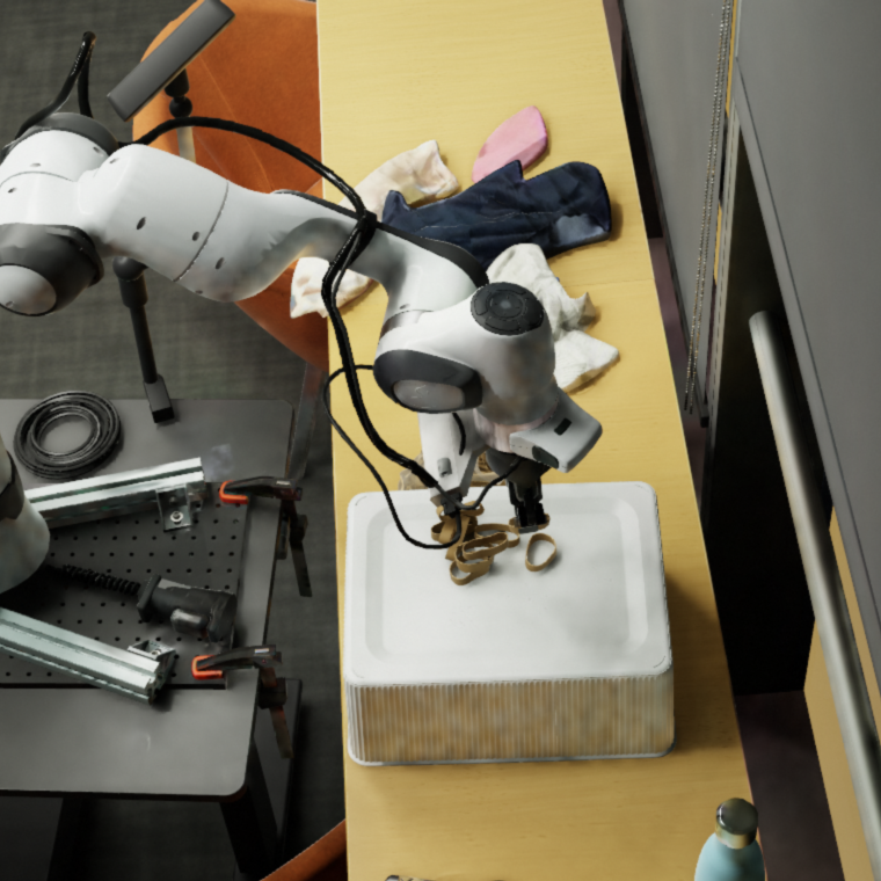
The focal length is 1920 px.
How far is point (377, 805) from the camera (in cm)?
219.0
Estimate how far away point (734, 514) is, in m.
2.683
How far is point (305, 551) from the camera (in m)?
3.358
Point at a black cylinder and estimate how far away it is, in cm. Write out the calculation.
Position in the image: (187, 614)
Edges: (137, 593), (232, 620)
Apparent size = √((232 - 137)² + (620 - 593)²) = 99 px
Physical size ≈ 12.1 cm
Depth = focal length × physical size / apparent size = 1920 × 12.1 / 99 = 234.7 cm
